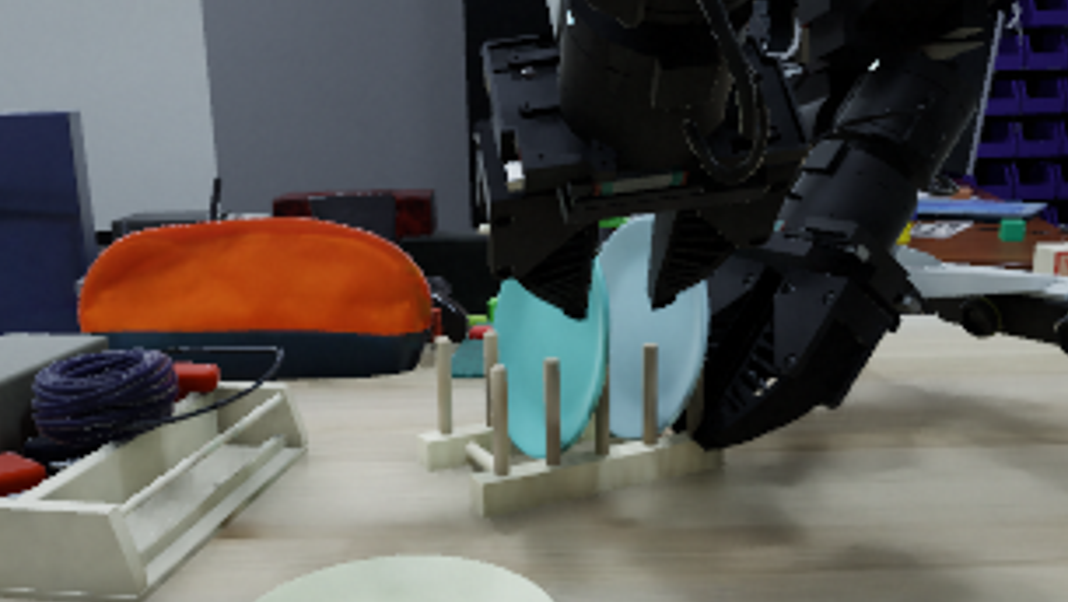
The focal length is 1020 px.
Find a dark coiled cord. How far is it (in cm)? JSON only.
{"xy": [64, 383], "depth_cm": 44.3}
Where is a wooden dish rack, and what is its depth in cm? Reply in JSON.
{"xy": [646, 460], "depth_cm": 48.6}
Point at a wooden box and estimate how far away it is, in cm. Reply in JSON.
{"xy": [159, 512], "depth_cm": 45.6}
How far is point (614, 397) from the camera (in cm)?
53.9
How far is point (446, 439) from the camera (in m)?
0.510
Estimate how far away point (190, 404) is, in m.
0.511
